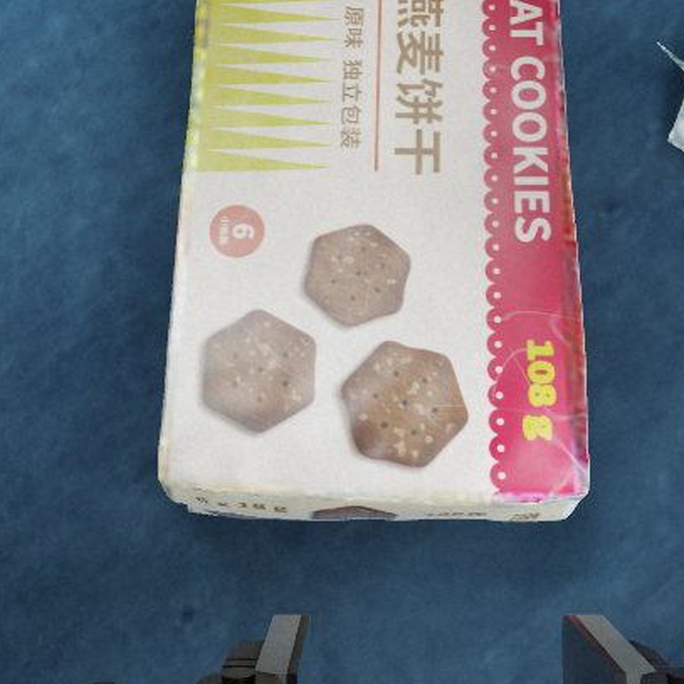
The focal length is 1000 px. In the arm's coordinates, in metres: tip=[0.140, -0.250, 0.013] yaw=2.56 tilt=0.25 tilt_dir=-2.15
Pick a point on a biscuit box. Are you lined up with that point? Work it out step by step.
Biscuit box: at (348, 205)
Going straight down, the gripper lands at: (413, 659)
Offset right in the picture ≈ -0.017 m
Offset up in the picture ≈ 0.108 m
Picture right, in the arm's axes = (cos(yaw), sin(yaw)) = (cos(2.56), sin(2.56)) = (-0.836, 0.549)
Picture up, in the arm's axes = (-sin(yaw), cos(yaw)) = (-0.549, -0.836)
Move = offset right × picture right + offset up × picture up = -0.017 × (-0.836, 0.549) + 0.108 × (-0.549, -0.836) = (-0.045, -0.100) m
Goal = tip + move = (0.140, -0.250) + (-0.045, -0.100) = (0.095, -0.350) m
Length of the move = √((-0.045)² + (-0.100)²) = 0.110 m
Lined up (within 0.02 m)? 0.110 ≥ 0.02, so no
